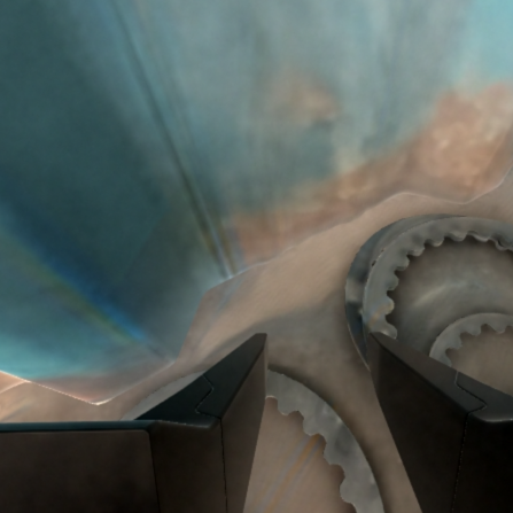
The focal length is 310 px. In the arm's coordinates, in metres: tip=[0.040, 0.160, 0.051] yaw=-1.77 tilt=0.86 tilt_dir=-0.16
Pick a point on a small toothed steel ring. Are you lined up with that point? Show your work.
Small toothed steel ring: pixel (448, 333)
Going straight down, the gripper lands at: (315, 376)
Error right in the image ≈ 0.064 m
Error up in the image ≈ 0.018 m
Image right, in the arm's axes = (cos(yaw), sin(yaw)) = (cos(-1.77), sin(-1.77)) = (-0.198, -0.980)
Image up, in the arm's axes = (-sin(yaw), cos(yaw)) = (0.980, -0.198)
Move = error right × image right + error up × image up = 0.064 × (-0.198, -0.980) + 0.018 × (0.980, -0.198) = (0.005, -0.066) m
Target = tip + move = (0.040, 0.160) + (0.005, -0.066) = (0.045, 0.094) m
Distance to move = √(0.005² + (-0.066)²) = 0.066 m
Lined up (within 0.02 m)? 0.066 ≥ 0.02, so no
